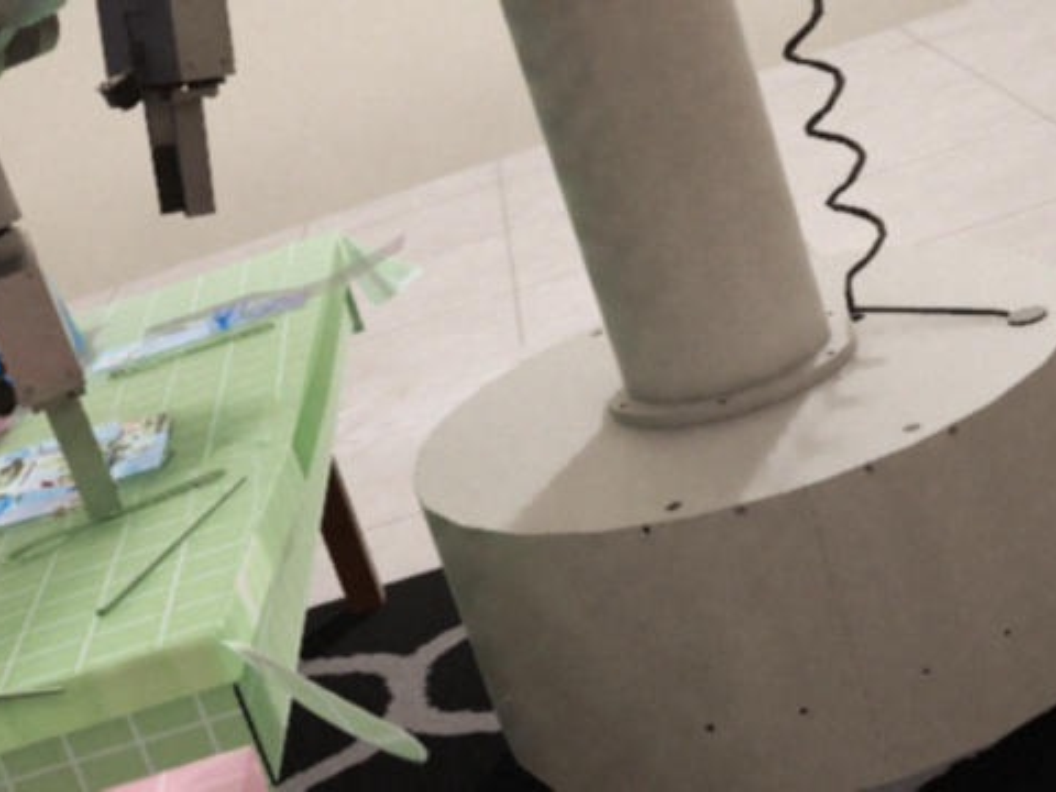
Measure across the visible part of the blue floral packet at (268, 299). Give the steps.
Physical size ≈ 29.7 cm
Endpoints: (97, 363), (398, 252)
Apparent size = √((398 − 97)² + (363 − 252)²) = 321 px
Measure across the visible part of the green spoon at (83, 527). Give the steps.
Physical size ≈ 16.4 cm
Endpoints: (0, 564), (222, 468)
Apparent size = √((222 − 0)² + (564 − 468)²) = 242 px
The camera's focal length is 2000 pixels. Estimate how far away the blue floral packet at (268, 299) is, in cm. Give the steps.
Depth = focal length × physical size / apparent size = 2000 × 29.7 / 321 = 185.0 cm
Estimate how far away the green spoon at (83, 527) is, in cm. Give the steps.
Depth = focal length × physical size / apparent size = 2000 × 16.4 / 242 = 135.5 cm
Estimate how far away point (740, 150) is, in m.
1.39
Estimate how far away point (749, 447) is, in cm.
135.4
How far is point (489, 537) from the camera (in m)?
1.38
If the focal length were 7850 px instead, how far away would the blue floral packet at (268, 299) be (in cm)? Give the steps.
Depth = focal length × physical size / apparent size = 7850 × 29.7 / 321 = 726.3 cm
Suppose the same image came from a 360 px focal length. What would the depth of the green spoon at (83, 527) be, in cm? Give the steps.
Depth = focal length × physical size / apparent size = 360 × 16.4 / 242 = 24.4 cm
